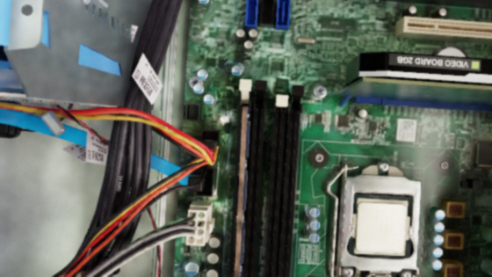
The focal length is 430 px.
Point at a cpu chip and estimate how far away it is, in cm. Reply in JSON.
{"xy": [372, 225], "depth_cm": 24.8}
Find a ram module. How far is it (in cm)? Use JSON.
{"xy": [241, 185], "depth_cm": 12.1}
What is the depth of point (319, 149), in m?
0.254
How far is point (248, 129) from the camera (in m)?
0.128
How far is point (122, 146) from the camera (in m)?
0.202
